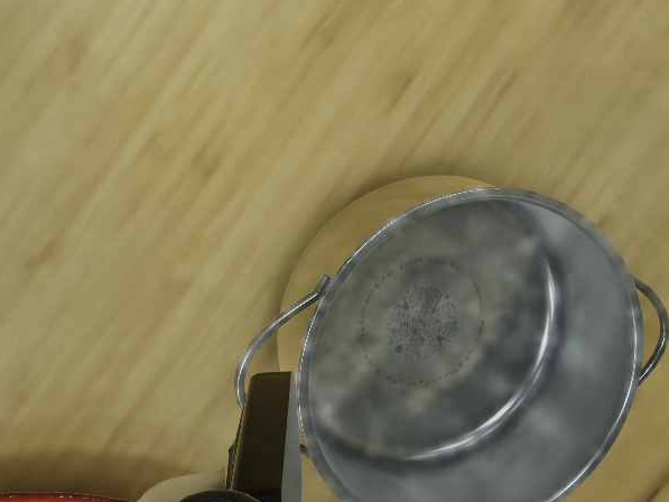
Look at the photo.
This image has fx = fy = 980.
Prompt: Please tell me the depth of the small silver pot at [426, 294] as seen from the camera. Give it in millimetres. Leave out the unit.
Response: 361

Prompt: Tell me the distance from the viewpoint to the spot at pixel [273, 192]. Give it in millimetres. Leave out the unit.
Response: 339

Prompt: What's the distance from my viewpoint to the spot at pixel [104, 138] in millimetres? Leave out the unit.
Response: 320

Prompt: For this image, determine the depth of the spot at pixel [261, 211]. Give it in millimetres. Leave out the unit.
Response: 339

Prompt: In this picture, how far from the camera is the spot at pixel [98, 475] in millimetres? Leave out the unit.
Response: 346

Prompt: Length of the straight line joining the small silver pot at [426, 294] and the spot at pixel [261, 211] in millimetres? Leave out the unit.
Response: 70

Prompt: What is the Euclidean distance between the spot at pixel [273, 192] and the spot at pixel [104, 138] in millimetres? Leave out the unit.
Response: 58

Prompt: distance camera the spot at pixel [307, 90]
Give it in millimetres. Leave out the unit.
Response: 334

